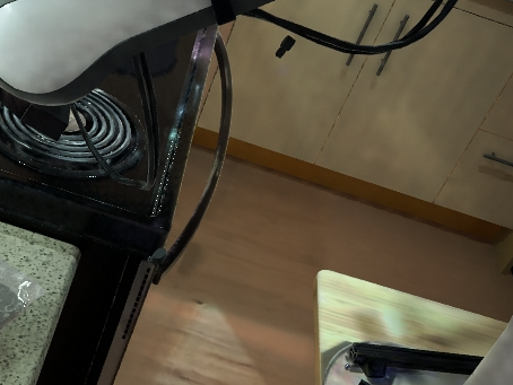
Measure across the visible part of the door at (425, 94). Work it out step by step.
Actual span ≈ 62.9 cm
Opposite edges: (380, 186), (466, 11)
Apparent span = √((466 − 380)² + (186 − 11)²) = 195 px
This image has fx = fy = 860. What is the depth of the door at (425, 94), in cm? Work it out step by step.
Distance from the camera = focal length × actual span ÷ apparent span = 860 × 62.9 ÷ 195 = 277.4 cm
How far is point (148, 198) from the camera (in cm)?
109.8
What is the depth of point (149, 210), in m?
1.079
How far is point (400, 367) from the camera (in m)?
1.116
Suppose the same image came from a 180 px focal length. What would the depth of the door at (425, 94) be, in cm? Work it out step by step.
Distance from the camera = focal length × actual span ÷ apparent span = 180 × 62.9 ÷ 195 = 58.1 cm
